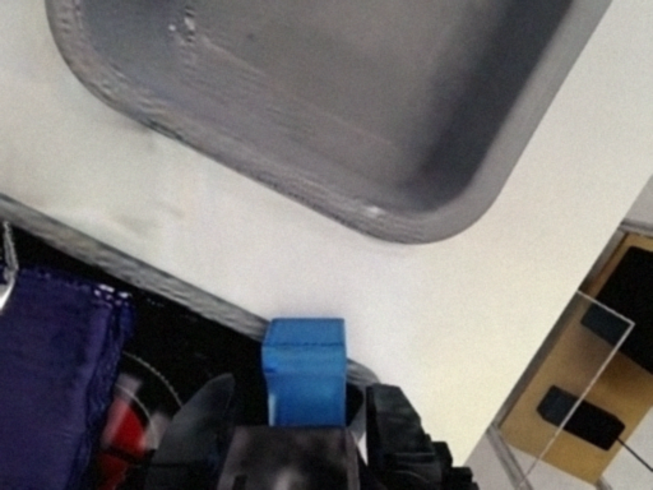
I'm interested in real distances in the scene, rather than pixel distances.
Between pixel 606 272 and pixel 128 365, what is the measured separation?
0.83m

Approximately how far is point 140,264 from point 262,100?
0.10m

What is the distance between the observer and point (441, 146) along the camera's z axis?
0.707 feet

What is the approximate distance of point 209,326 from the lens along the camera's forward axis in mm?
184

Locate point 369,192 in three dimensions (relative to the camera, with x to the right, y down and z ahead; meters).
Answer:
(0.018, -0.022, 0.189)

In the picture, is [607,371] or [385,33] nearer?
[385,33]

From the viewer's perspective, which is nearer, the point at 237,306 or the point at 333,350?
the point at 333,350

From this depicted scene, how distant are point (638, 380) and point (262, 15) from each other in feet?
3.04

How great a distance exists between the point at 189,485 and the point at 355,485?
0.184 ft

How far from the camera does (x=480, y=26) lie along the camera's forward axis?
0.717 ft

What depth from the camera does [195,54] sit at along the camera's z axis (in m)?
0.23

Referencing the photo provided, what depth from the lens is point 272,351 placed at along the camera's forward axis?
155 millimetres

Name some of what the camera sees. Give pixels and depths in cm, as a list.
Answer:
- blue block (318, 377): 16.1 cm

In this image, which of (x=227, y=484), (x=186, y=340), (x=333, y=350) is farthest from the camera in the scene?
(x=186, y=340)

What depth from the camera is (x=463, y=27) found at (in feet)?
0.73

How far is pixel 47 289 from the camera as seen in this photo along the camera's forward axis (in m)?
0.17

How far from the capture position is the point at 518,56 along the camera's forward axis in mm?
178

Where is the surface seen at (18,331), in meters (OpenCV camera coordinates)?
(-0.114, 0.032, 0.168)
